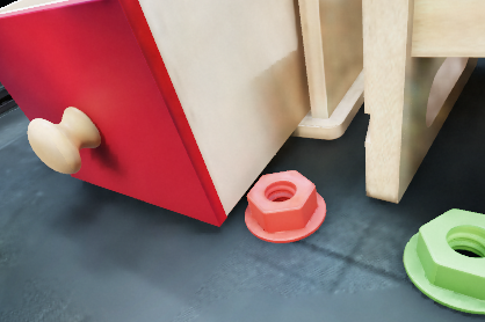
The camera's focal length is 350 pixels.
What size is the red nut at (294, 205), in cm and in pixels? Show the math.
True span ≈ 3.4 cm
Edge pixels: (244, 213), (323, 201)
Span in the image = √((323 − 244)² + (213 − 201)²) = 80 px
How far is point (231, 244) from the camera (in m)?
0.145
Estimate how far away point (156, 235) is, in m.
0.161
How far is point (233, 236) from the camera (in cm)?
14.8
